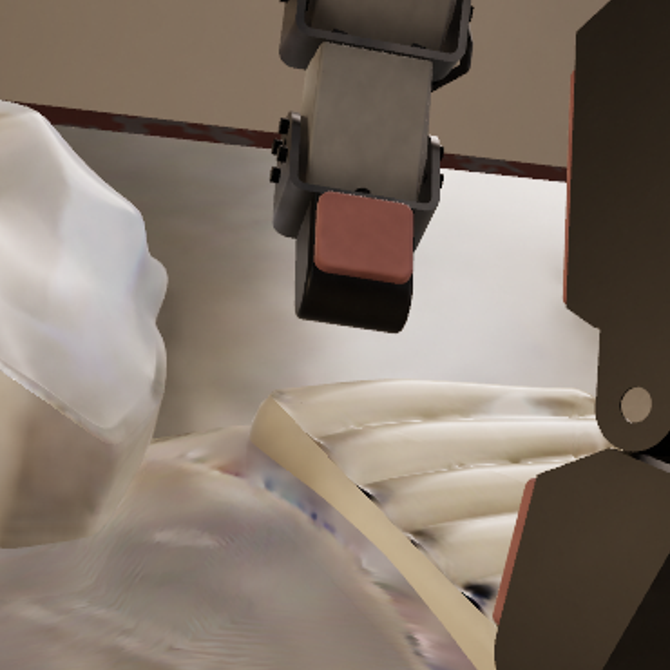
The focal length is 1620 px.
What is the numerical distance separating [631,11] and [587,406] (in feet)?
0.623

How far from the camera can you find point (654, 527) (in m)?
0.177

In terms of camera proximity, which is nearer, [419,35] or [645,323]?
[645,323]

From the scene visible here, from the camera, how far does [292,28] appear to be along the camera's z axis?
381 millimetres

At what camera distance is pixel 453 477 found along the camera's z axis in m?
0.320

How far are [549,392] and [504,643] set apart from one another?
18.3 centimetres

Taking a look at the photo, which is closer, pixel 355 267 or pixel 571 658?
pixel 571 658

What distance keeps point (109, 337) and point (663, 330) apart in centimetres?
17.6

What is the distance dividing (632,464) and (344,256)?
181 millimetres

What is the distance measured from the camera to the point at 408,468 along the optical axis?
0.323 metres

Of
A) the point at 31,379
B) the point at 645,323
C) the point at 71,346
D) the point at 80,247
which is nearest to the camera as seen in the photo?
the point at 645,323

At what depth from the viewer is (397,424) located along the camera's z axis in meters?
0.335

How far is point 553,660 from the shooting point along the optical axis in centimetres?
18.3

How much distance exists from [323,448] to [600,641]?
145 millimetres

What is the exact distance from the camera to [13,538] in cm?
29.1

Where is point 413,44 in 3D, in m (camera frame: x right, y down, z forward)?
(0.019, -0.069, 0.384)

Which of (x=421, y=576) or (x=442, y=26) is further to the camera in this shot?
(x=442, y=26)

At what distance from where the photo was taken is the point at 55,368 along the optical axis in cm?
29.3

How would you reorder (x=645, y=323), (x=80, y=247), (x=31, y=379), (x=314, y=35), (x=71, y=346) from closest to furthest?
(x=645, y=323)
(x=31, y=379)
(x=71, y=346)
(x=80, y=247)
(x=314, y=35)

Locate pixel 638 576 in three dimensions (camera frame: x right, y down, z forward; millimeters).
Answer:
(33, 26, 178)

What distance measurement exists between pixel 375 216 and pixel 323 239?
0.015 metres

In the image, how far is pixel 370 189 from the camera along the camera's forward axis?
0.375 m

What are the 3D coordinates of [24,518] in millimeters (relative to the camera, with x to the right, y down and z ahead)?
(-56, 33, 290)
